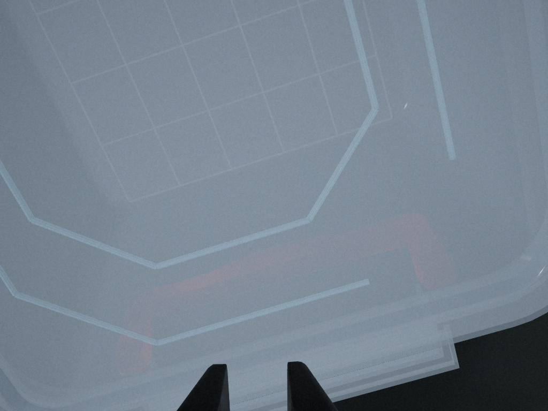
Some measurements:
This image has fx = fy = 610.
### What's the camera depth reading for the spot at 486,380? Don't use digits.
Two hundred seventy-two millimetres

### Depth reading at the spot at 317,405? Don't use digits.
Ninety-one millimetres

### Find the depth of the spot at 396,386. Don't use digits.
Two hundred seventy-one millimetres

